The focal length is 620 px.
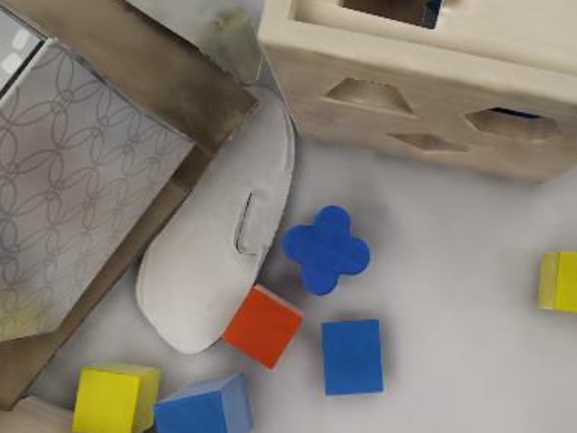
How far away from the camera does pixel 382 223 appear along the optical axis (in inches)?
13.28

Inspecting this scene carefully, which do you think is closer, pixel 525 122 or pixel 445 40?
pixel 445 40

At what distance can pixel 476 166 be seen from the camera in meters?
0.320

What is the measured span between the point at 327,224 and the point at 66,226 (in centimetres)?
11.7

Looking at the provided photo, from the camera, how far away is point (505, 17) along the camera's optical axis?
0.686 ft

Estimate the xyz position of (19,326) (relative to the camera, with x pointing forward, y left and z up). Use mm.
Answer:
(258, 104, -43)

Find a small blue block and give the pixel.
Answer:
[362,350]

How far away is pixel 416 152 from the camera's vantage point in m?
0.320

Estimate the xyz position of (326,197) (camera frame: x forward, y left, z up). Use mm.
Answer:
(342, -22, 11)

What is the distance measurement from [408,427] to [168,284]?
0.148 m

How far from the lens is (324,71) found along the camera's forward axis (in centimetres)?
22.2

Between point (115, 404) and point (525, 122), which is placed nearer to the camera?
point (525, 122)

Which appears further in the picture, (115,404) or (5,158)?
(115,404)

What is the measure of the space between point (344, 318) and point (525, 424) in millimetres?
110

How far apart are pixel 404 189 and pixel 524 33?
140 mm

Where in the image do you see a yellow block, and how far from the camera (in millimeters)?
[121, 409], 312 millimeters

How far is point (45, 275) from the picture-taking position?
24.9 cm

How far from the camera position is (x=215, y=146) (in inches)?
12.31

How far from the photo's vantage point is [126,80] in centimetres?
30.5
